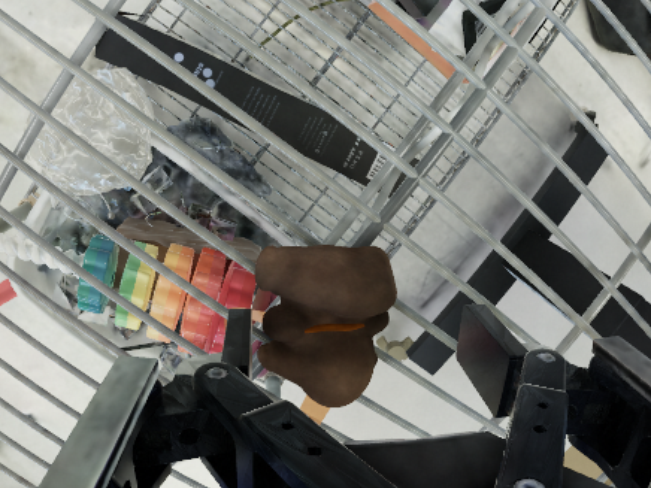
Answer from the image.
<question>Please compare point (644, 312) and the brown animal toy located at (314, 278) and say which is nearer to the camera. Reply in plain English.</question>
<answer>The brown animal toy located at (314, 278) is nearer the lens.</answer>
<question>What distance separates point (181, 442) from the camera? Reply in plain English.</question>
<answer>The depth is 4.4 in.</answer>
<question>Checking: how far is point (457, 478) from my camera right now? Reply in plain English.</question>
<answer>It's 3.4 in away.</answer>
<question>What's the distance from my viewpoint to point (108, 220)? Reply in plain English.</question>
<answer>28.2 in, roughly.</answer>
